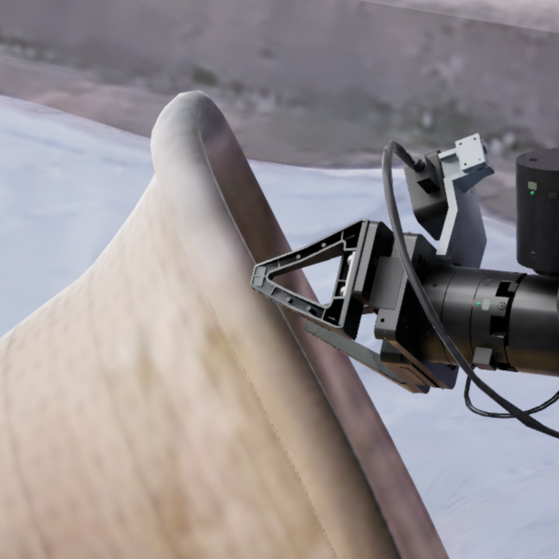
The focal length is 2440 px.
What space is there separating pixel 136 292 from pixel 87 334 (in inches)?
1.81

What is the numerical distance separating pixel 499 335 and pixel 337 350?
521 millimetres

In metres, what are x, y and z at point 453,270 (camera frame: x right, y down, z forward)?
(0.100, -0.005, 1.404)

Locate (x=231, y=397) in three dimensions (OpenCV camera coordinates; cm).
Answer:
(-2.9, 7.1, 147.6)

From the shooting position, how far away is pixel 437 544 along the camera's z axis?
187.6 cm

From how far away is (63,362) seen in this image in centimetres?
156.0

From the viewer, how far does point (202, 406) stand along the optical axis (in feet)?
4.881

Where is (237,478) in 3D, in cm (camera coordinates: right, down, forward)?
(-2.6, 12.1, 147.9)

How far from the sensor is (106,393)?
1.529 meters

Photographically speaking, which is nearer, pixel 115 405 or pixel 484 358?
pixel 484 358

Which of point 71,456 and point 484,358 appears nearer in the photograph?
point 484,358

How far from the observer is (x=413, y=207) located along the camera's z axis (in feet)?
4.718

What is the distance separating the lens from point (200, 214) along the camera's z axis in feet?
4.857

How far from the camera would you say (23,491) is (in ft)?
5.018

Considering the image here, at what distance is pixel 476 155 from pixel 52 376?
325 mm

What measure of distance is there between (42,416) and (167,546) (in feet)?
0.388

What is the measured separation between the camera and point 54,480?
152.7cm

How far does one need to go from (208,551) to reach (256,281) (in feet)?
0.596

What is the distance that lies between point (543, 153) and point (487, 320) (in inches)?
3.91

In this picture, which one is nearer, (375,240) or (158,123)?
(375,240)

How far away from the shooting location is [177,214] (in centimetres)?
149.5
